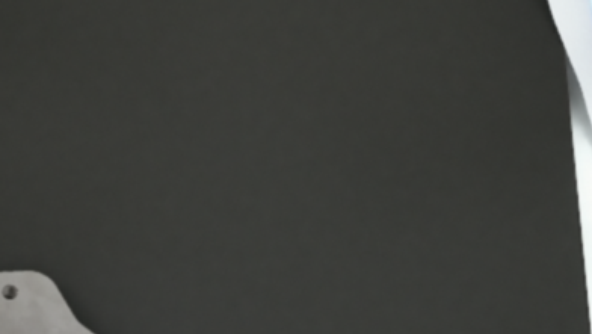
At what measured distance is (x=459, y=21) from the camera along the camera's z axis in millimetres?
1110

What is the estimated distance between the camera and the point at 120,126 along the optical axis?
1.01 m

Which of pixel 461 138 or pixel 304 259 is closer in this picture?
pixel 304 259

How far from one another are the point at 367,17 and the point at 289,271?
192 mm

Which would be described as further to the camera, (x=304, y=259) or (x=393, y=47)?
(x=393, y=47)

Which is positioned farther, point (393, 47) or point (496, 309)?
point (393, 47)

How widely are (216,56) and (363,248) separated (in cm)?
14.9

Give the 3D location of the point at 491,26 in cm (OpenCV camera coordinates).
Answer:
(12.5, -8.9, 111.5)

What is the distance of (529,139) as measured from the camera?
1.08 metres

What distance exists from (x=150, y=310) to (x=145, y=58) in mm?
165

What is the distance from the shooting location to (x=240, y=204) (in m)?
1.00

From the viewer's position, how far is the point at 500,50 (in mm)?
1106

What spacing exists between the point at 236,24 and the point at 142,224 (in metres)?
0.15

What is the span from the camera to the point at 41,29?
1.03 metres

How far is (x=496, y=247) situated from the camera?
1.03m

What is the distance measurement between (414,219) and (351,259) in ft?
0.16

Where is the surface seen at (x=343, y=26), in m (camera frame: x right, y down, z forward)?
(0.030, -0.087, 1.086)

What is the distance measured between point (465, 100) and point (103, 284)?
0.870 ft

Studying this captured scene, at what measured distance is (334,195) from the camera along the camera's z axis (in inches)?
40.16

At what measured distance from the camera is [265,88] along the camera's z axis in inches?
41.23

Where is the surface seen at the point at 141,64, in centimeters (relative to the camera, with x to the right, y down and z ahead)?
(-9.1, -6.1, 103.4)
